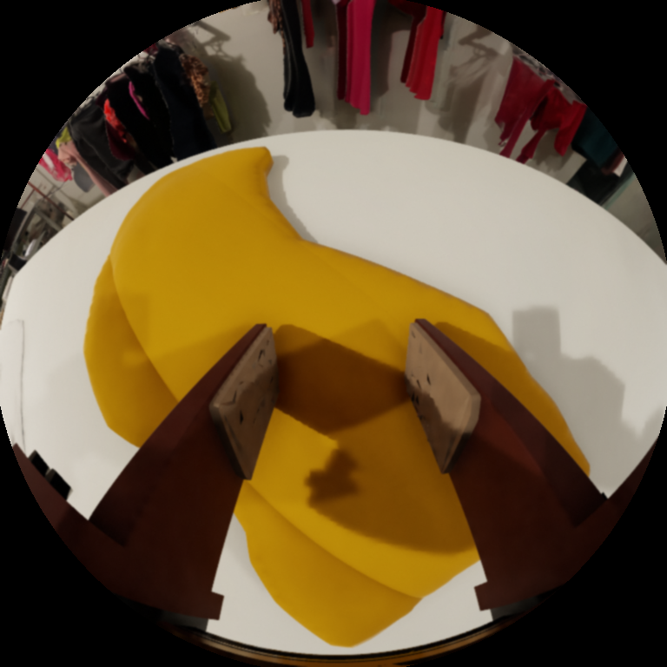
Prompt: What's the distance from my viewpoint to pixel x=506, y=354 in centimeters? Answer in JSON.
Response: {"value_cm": 8.3}

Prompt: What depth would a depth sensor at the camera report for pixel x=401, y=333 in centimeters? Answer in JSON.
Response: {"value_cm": 8.1}

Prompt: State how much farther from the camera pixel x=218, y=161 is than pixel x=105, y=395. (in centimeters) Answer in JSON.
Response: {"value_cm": 4.6}

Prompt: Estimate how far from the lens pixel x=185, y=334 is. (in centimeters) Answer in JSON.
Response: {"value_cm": 7.6}

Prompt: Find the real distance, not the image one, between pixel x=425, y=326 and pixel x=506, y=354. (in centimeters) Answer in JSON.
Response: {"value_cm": 5.5}

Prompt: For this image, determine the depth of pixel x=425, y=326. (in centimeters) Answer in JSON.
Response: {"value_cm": 6.3}

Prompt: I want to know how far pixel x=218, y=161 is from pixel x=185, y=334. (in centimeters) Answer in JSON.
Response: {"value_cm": 11.8}

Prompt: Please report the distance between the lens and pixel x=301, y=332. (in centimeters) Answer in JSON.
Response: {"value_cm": 7.8}

